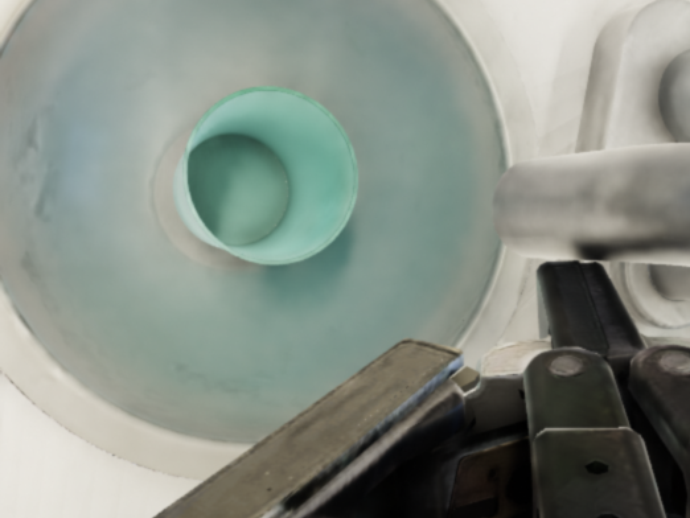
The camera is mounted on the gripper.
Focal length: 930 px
Set the gripper width for the teal cup: how wide is it? Roughly is fine.
Answer: 0.05 metres
Looking at this photo, what's the depth of the teal cup? Roughly is fine.
Answer: 0.31 metres
